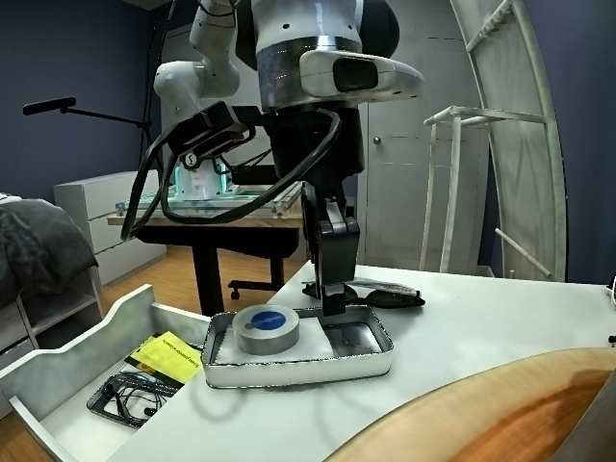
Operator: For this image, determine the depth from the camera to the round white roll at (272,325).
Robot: 0.243 m
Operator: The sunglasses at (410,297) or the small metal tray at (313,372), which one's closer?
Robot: The small metal tray
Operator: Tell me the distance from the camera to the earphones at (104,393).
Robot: 0.340 m
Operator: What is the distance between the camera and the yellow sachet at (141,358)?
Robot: 0.423 m
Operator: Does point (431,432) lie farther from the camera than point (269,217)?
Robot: No
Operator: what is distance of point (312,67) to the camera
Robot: 0.193 m
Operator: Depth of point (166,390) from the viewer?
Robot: 0.377 m
